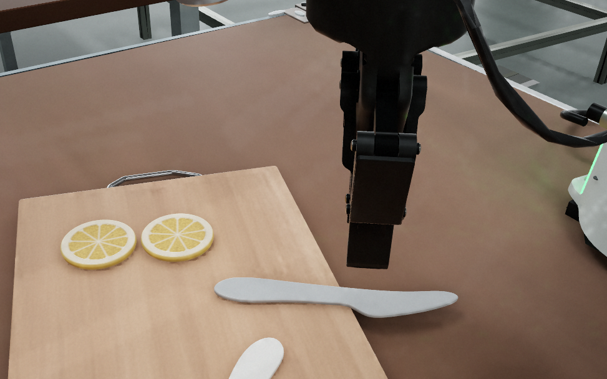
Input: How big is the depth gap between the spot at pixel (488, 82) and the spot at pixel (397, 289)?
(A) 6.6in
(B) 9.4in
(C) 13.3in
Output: (C)
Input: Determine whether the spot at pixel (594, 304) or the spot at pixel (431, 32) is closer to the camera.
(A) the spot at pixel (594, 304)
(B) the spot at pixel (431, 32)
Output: (B)
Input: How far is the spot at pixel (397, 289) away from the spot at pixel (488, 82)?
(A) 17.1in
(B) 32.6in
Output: (A)
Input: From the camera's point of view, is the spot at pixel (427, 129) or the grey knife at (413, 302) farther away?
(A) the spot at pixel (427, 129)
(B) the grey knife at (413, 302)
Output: (A)
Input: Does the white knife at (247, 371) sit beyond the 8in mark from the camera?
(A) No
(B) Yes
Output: (B)
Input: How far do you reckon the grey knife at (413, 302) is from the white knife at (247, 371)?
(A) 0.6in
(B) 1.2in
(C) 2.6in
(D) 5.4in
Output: (D)
